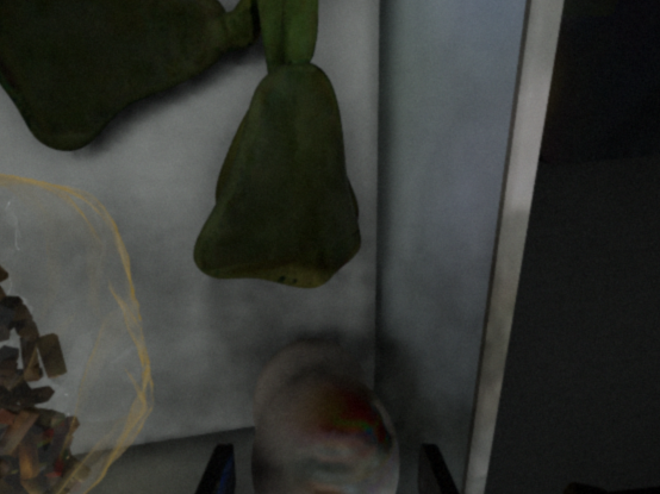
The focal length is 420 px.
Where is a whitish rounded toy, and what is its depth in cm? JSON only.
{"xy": [341, 448], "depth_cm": 14.5}
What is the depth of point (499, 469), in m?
1.579
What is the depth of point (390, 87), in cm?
18.0
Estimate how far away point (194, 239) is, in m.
0.191
